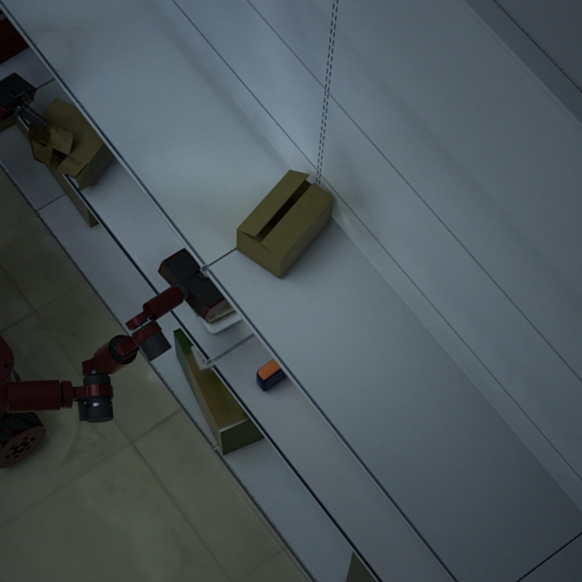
> Please report the distance between the lens and the point at 200,241. Measure in m. Answer in JSON.
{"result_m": 3.30}
> Give me the direct distance from the point at 51,333 to the point at 29,579. Measure in m. Answer in JSON.
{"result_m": 0.73}
> Say the depth of the cardboard box at 304,202. Measure in m. Answer in JSON.
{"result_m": 3.24}
